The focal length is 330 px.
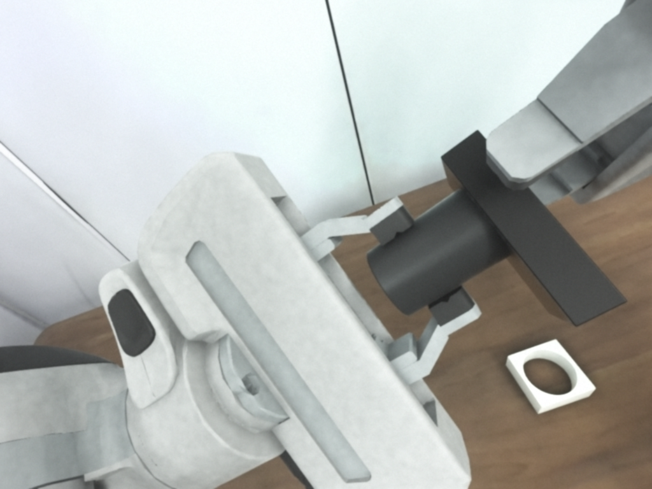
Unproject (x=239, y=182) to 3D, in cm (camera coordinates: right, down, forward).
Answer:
(-3.9, -2.8, 15.2)

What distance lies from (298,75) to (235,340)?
33.6 cm

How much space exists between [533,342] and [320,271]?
0.957ft

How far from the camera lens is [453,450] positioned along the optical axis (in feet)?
0.504

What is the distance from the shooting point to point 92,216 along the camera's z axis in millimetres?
456

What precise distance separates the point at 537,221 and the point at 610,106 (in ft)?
0.146

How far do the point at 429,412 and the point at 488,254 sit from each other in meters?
0.090

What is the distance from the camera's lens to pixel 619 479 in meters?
0.253

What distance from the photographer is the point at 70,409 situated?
16.0 centimetres

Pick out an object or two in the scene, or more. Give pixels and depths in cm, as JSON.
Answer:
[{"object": "dark grey peg", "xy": [546, 251], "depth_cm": 11.6}]

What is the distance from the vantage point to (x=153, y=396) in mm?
156

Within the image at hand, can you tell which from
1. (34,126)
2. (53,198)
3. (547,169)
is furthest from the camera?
(53,198)

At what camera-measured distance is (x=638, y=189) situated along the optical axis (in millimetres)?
420

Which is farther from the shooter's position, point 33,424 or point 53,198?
point 53,198

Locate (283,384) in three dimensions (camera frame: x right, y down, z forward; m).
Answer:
(-0.021, 0.071, 0.167)

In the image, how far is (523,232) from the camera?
0.120 metres

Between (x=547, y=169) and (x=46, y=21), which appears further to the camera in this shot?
(x=46, y=21)

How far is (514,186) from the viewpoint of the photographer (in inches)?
4.06
